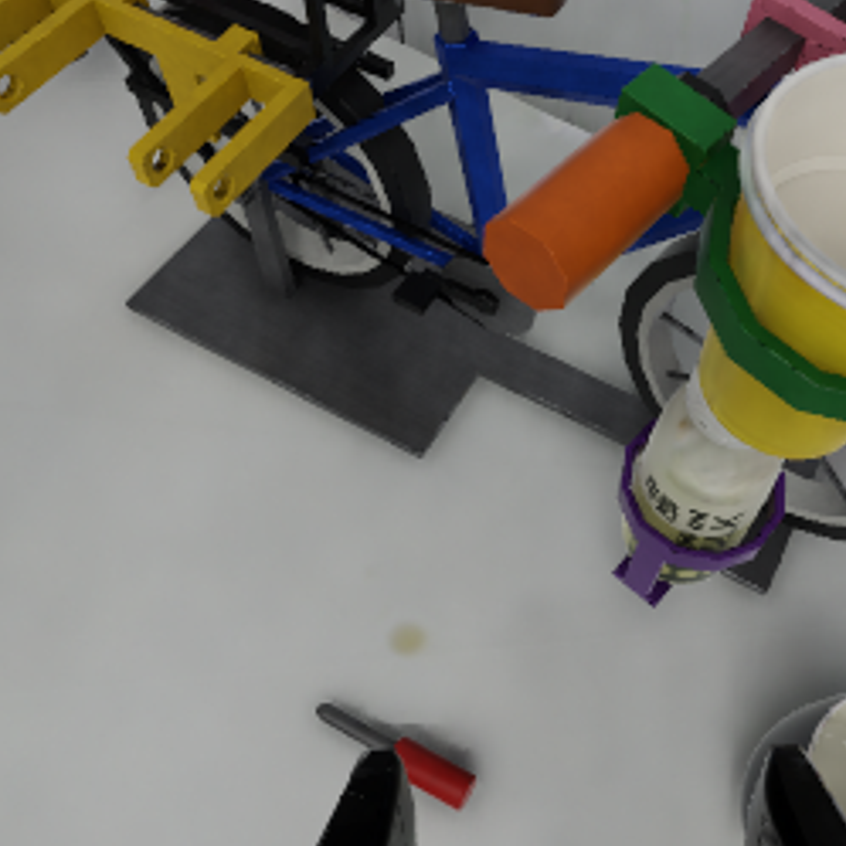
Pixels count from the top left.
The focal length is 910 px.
distance from camera to the grip at (x=565, y=225) - 20 centimeters.
farthest of the bike at (x=331, y=297) and the cup holder - The bike.
direct distance the cup holder at (x=735, y=327)–the bike at (x=331, y=297) - 40 centimeters.
